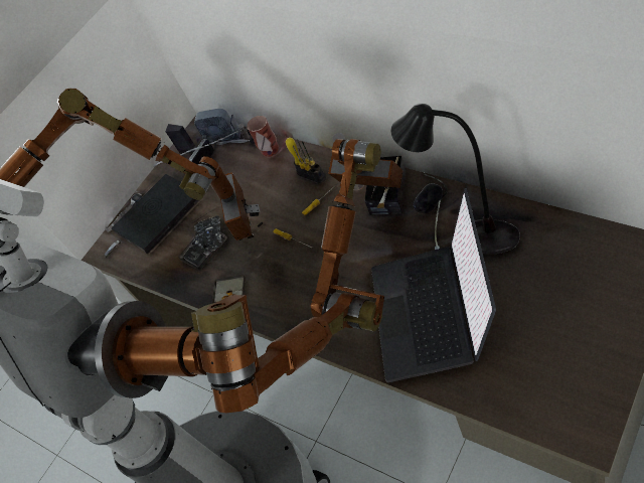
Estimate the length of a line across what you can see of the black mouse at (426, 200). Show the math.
Physical span ≈ 9.3 cm
Opposite edges: (417, 212), (438, 185)
Span in the image = √((438 − 417)² + (212 − 185)²) = 34 px
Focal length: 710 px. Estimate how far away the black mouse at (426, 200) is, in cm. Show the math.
Distance from the camera = focal length × physical span ÷ span in the image = 710 × 9.3 ÷ 34 = 194.2 cm
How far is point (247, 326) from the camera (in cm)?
113.0
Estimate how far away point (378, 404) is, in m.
2.39
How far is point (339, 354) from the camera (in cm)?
168.1
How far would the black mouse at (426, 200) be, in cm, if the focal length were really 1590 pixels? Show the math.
Distance from the camera = focal length × physical span ÷ span in the image = 1590 × 9.3 ÷ 34 = 434.9 cm
